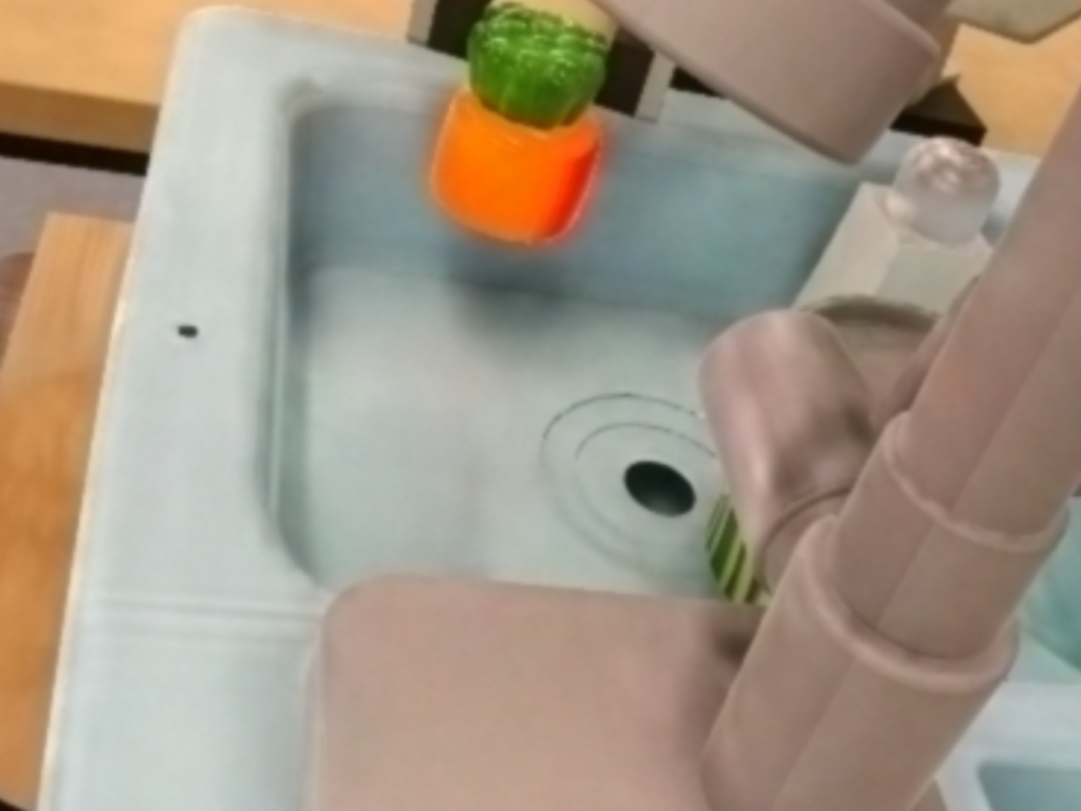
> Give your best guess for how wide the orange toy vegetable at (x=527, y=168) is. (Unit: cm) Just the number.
3.4
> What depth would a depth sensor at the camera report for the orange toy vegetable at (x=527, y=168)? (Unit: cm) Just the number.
30.5
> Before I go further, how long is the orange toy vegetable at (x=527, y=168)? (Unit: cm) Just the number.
5.0
